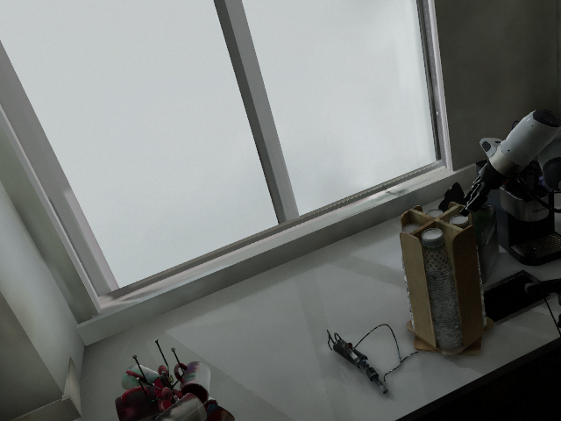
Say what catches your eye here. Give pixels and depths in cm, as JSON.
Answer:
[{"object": "mug tree", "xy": [149, 398], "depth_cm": 150.4}, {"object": "coffeemaker drip tray", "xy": [540, 246], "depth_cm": 210.6}, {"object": "wooden cup holder", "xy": [466, 267], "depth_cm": 164.9}, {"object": "gadget", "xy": [344, 353], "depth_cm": 186.5}]

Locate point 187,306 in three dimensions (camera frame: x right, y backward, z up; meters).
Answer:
(-0.420, -2.417, -0.432)

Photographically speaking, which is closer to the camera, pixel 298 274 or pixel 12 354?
pixel 12 354

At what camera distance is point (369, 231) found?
2590mm

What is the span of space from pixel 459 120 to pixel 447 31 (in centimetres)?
43.3

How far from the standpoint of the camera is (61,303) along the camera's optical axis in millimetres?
2252

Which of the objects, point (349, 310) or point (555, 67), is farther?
point (555, 67)

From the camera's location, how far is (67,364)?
6.816 ft

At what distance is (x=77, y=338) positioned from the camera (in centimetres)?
229.2

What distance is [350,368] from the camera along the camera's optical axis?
1.852m

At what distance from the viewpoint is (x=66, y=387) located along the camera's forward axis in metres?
1.979

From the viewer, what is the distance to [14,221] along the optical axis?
204.5 cm

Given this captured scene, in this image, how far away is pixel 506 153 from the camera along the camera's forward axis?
1381 millimetres

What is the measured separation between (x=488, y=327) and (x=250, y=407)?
0.850 m

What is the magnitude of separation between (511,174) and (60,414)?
67.53 inches

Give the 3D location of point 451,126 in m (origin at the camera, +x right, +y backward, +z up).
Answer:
(0.825, -2.583, 0.403)

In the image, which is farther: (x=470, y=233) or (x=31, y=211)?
(x=31, y=211)

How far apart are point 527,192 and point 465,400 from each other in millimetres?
731
